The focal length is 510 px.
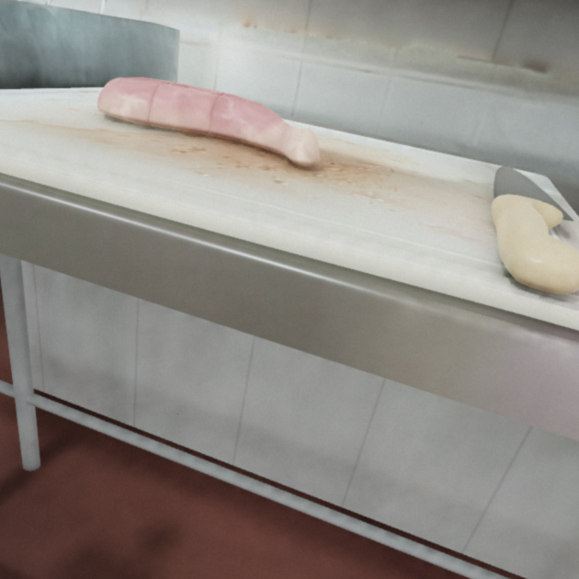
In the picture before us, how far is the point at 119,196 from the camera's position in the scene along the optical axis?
26.8cm

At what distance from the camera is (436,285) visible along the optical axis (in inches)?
9.36

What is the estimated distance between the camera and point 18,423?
1.097 metres

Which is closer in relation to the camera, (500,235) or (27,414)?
(500,235)

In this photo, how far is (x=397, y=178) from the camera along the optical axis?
0.416 metres

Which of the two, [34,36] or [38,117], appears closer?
[38,117]

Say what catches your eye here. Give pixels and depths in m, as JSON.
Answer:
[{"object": "raw pink meat", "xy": [236, 127], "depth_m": 0.427}, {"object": "knife", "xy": [522, 206], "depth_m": 0.291}]

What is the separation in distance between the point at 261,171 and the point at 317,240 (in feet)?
0.417

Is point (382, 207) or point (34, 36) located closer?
point (382, 207)

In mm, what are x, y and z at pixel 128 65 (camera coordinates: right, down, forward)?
(-224, -304, 739)

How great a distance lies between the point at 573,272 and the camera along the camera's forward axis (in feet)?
0.706

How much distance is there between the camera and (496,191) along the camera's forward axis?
0.374 meters

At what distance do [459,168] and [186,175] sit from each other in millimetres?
309

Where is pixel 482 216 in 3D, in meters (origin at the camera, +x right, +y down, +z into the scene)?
(0.126, -0.046, 0.349)

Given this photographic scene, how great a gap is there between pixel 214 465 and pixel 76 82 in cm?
69.8

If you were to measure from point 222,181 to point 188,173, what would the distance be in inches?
0.87

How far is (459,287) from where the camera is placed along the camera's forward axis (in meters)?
0.235

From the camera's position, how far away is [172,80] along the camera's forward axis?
2.854 feet
